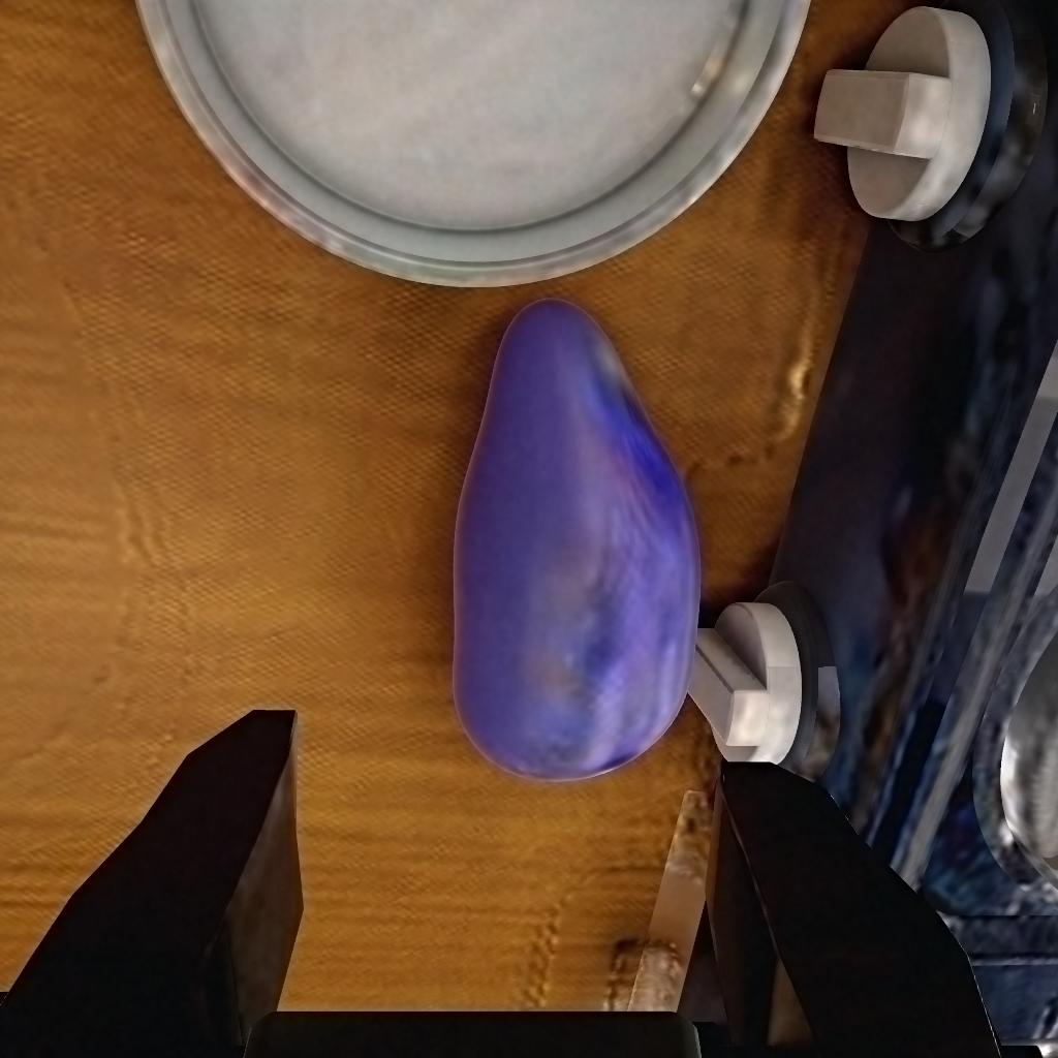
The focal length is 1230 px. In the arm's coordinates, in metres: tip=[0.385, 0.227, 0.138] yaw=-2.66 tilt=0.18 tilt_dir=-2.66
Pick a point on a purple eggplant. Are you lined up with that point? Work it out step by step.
Purple eggplant: pixel (552, 678)
Going straight down, the gripper lands at: (459, 632)
Error right in the picture ≈ 0.011 m
Error up in the picture ≈ 0.000 m
Picture right, in the arm's axes = (cos(yaw), sin(yaw)) = (cos(-2.66), sin(-2.66)) = (-0.886, -0.463)
Picture up, in the arm's axes = (-sin(yaw), cos(yaw)) = (0.463, -0.886)
Move = error right · picture right + error up · picture up = 0.011 · (-0.886, -0.463) + 0.000 · (0.463, -0.886) = (-0.010, -0.005) m
Target = tip + move = (0.385, 0.227) + (-0.010, -0.005) = (0.375, 0.222) m
Distance to move = √((-0.010)² + (-0.005)²) = 0.011 m
Lined up (within 0.02 m)? 0.011 < 0.02, so yes
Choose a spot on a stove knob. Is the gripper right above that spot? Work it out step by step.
Stove knob: pixel (910, 174)
Going straight down, the gripper lands at: (459, 632)
Error right in the picture ≈ 0.062 m
Error up in the picture ≈ 0.067 m
Picture right, in the arm's axes = (cos(yaw), sin(yaw)) = (cos(-2.66), sin(-2.66)) = (-0.886, -0.463)
Picture up, in the arm's axes = (-sin(yaw), cos(yaw)) = (0.463, -0.886)
Move = error right · picture right + error up · picture up = 0.062 · (-0.886, -0.463) + 0.067 · (0.463, -0.886) = (-0.024, -0.088) m
Target = tip + move = (0.385, 0.227) + (-0.024, -0.088) = (0.361, 0.139) m
Distance to move = √((-0.024)² + (-0.088)²) = 0.091 m
Lined up (within 0.02 m)? 0.091 ≥ 0.02, so no
